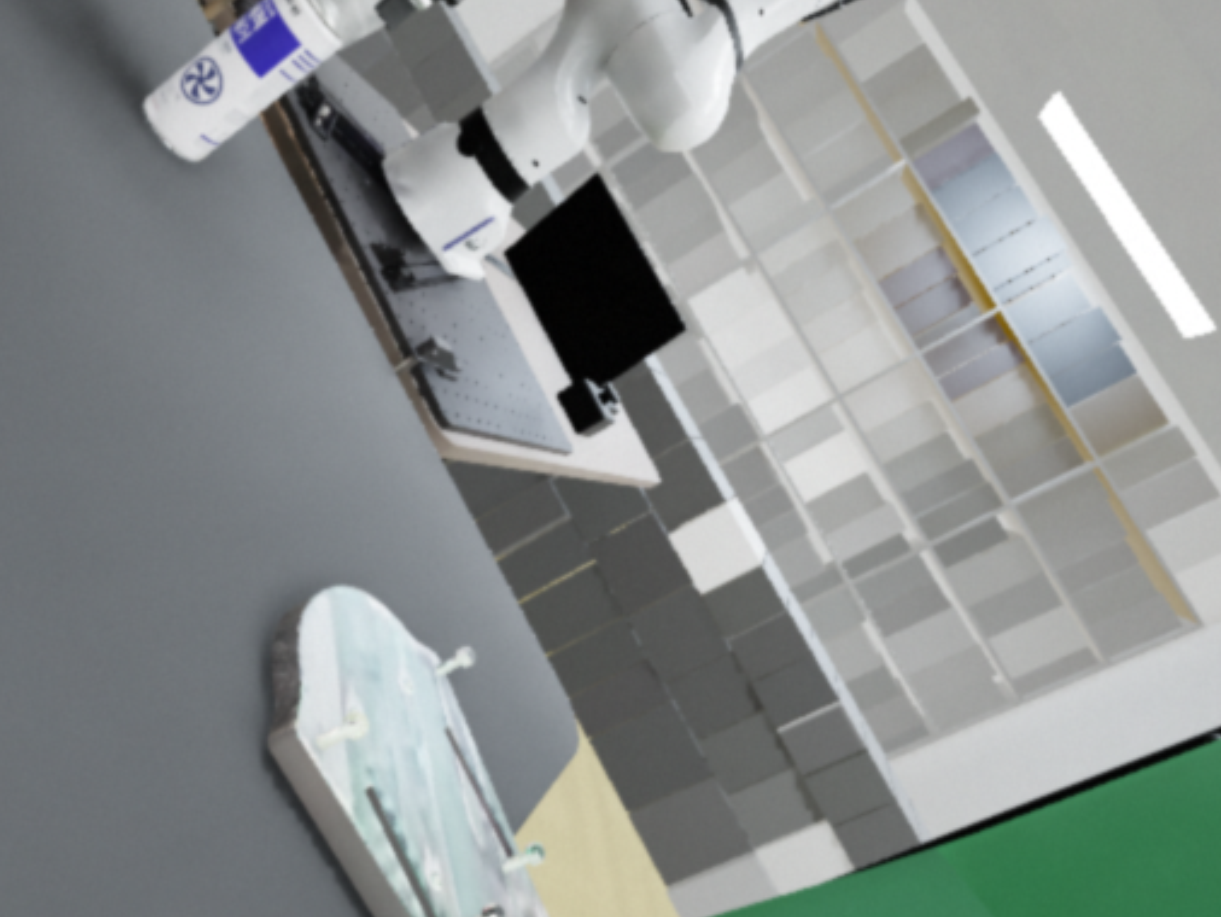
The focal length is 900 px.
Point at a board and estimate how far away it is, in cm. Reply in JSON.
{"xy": [401, 833], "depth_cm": 49.9}
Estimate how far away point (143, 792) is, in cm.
39.1
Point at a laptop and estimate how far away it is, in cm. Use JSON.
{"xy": [585, 261], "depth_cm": 165.5}
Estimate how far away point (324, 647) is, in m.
0.526
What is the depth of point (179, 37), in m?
0.880
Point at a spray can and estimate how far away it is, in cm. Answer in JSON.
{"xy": [230, 100], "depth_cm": 71.1}
